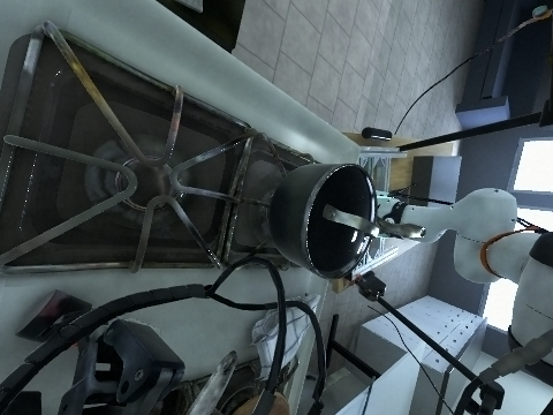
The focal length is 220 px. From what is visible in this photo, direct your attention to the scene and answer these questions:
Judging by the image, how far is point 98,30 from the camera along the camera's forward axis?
0.221 metres

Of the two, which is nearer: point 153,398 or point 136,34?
point 153,398

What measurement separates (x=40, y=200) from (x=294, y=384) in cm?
54.6

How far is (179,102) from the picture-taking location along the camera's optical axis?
0.238m

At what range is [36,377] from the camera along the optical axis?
0.760ft

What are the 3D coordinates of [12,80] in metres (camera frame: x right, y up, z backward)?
(-0.219, 0.106, -0.193)

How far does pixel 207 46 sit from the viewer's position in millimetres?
267

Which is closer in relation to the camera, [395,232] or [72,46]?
[72,46]

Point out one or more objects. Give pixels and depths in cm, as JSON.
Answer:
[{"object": "pan lid", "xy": [339, 251], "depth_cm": 29.3}, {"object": "grate", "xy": [29, 68], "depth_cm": 19.5}, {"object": "black saucepan", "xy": [285, 220], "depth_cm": 28.2}]

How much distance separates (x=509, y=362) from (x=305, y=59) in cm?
174.9

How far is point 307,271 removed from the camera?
1.508ft

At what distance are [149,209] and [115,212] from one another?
0.211ft

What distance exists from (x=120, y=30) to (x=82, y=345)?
0.287 meters

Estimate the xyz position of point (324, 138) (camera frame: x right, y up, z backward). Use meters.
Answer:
(0.096, 0.134, -0.422)

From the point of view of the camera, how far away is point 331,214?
0.263 meters

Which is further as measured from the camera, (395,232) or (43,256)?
(395,232)

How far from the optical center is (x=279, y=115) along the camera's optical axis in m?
0.356

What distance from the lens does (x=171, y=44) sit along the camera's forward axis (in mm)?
252
